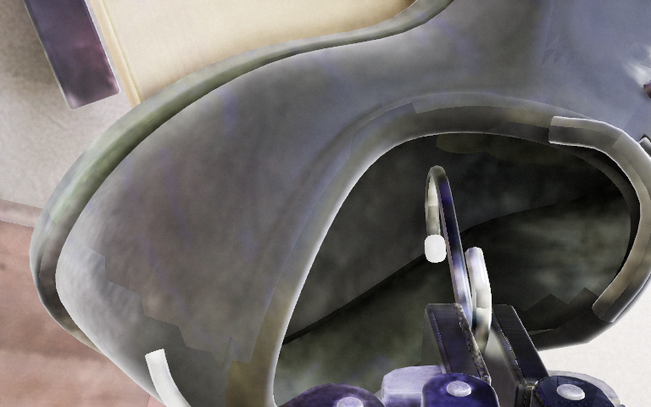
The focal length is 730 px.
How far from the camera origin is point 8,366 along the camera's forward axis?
1142mm

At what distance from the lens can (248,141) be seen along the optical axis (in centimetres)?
18.4

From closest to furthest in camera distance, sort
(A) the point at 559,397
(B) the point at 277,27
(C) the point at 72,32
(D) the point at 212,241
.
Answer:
(A) the point at 559,397 → (D) the point at 212,241 → (B) the point at 277,27 → (C) the point at 72,32

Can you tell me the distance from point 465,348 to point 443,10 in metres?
0.14

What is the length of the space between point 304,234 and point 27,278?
3.510 ft

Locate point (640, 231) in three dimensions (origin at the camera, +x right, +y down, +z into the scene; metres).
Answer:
(0.079, 0.007, 0.183)

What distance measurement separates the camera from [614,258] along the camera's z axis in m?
0.22

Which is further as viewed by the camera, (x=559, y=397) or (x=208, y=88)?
(x=208, y=88)

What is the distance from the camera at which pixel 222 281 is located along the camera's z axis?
0.16m

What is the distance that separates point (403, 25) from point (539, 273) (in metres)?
0.09

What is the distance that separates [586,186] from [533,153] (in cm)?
3.7

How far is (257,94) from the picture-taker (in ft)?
0.65

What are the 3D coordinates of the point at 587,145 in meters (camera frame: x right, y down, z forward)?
(0.064, -0.014, 0.180)

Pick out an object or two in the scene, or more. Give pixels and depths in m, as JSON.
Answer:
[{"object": "metal hook", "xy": [482, 304], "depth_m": 0.143}]

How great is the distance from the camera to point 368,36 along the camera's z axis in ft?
0.75

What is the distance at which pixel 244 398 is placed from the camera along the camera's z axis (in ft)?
0.48

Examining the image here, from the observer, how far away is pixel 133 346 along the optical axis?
164 millimetres

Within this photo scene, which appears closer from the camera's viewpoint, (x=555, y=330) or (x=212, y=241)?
(x=212, y=241)
